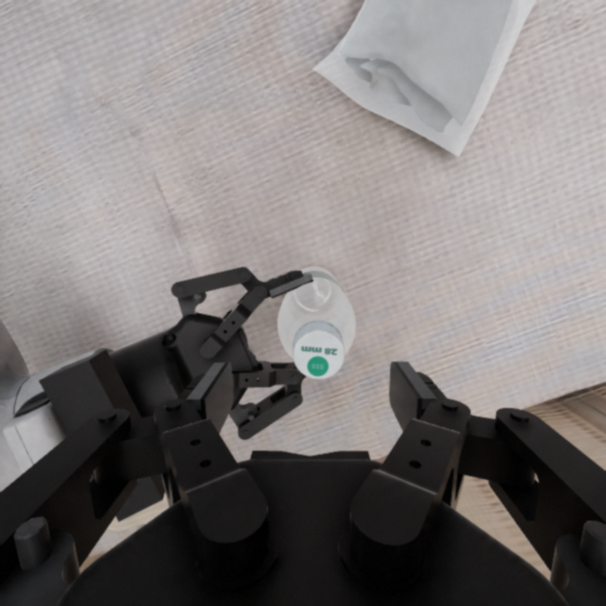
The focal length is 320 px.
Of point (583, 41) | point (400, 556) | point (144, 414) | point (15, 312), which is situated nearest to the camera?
point (400, 556)

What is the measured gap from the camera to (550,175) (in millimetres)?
372

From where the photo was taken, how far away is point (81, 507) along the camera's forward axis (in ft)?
0.261

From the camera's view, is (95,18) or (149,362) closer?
(149,362)

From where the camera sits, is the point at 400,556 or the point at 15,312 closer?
the point at 400,556

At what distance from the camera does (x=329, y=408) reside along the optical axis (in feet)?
1.420

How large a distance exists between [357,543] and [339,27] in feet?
1.474

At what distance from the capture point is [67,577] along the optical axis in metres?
0.064

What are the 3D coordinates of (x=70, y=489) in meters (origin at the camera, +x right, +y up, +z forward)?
(-0.055, -0.044, 0.076)

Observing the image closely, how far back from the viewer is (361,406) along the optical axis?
43.2 cm

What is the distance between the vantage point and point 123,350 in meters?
0.235

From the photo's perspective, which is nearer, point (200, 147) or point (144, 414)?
point (144, 414)

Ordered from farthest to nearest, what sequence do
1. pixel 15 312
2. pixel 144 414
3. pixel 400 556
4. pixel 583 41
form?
pixel 15 312 → pixel 583 41 → pixel 144 414 → pixel 400 556

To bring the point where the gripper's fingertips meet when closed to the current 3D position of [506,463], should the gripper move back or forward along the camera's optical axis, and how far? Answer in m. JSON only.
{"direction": "back", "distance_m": 0.057}

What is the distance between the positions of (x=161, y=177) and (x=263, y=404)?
0.291m

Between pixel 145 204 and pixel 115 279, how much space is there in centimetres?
10.3

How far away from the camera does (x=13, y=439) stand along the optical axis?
6.19 inches

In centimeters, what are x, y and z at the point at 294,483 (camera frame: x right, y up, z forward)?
(-0.2, -4.1, 7.4)

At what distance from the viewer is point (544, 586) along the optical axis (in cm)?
5.2

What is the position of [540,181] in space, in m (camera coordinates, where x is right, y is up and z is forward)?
(0.275, 0.141, 0.373)

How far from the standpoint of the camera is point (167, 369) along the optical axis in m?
0.221

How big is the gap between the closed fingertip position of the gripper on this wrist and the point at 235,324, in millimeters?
109

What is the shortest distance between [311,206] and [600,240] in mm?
348

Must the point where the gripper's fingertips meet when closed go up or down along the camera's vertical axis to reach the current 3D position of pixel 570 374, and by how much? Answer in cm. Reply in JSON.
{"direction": "down", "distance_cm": 5.6}

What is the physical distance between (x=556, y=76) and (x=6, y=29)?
60.7cm

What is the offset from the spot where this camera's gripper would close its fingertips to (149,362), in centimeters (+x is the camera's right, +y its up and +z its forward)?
(-11.0, -0.5, 7.0)

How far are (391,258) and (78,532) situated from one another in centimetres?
37.2
